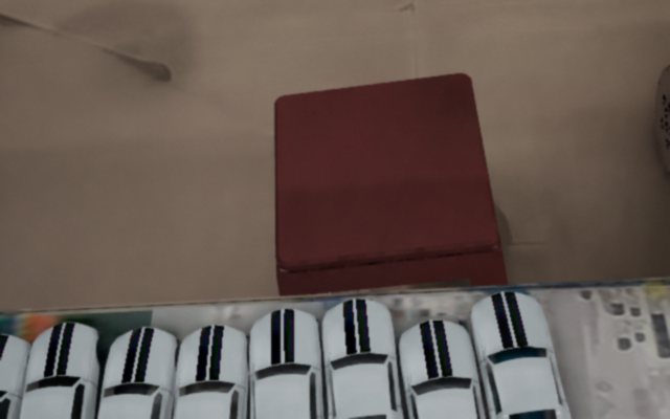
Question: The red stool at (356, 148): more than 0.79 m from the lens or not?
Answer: yes

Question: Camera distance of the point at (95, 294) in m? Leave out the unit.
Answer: 1.50

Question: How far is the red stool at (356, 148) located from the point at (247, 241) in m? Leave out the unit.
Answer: 0.53

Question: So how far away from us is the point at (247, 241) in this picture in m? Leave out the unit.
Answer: 1.52

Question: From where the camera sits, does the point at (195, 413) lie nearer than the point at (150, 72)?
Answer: yes

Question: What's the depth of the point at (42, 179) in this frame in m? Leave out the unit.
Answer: 1.67

